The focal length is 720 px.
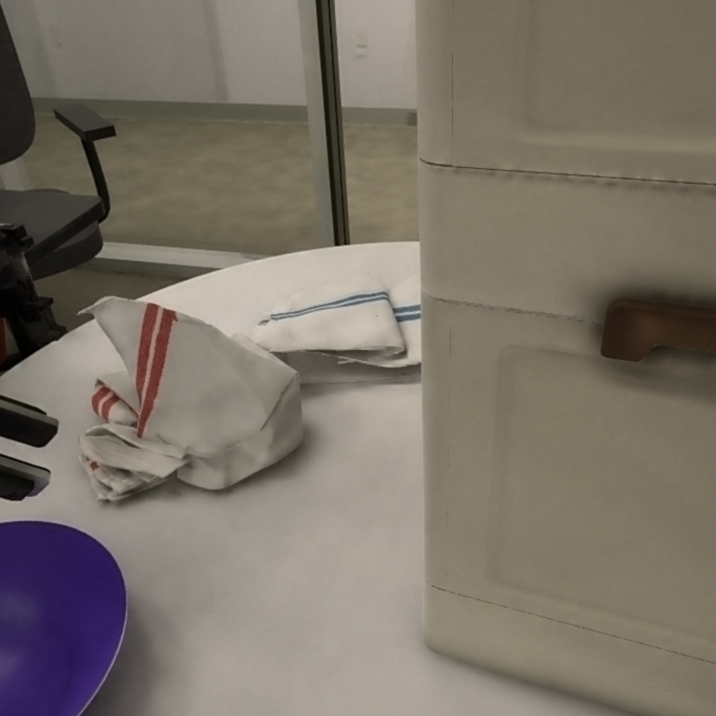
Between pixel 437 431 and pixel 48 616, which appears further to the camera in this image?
pixel 48 616

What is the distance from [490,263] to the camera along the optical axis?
307 mm

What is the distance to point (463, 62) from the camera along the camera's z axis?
26.6 centimetres

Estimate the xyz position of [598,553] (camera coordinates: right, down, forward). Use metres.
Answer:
(0.127, 0.103, 0.379)

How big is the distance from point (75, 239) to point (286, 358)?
3.649 ft

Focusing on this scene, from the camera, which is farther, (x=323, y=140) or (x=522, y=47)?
(x=323, y=140)

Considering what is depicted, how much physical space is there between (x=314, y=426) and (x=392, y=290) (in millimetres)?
224

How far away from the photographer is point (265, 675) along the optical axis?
47.0 centimetres

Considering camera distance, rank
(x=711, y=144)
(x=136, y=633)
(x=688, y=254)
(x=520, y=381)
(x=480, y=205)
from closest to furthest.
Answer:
(x=711, y=144), (x=688, y=254), (x=480, y=205), (x=520, y=381), (x=136, y=633)

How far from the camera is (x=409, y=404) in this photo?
69.6 cm

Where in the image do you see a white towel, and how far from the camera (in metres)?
(198, 421), 0.601 metres

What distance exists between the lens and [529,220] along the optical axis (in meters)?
0.290

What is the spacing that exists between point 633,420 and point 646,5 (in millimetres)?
173

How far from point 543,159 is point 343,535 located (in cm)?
37.0

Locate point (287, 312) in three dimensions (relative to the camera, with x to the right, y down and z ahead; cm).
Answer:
(-7.7, -5.0, 79.1)

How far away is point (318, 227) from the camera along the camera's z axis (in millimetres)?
2269

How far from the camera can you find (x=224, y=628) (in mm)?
501

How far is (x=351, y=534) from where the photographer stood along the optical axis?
0.565m
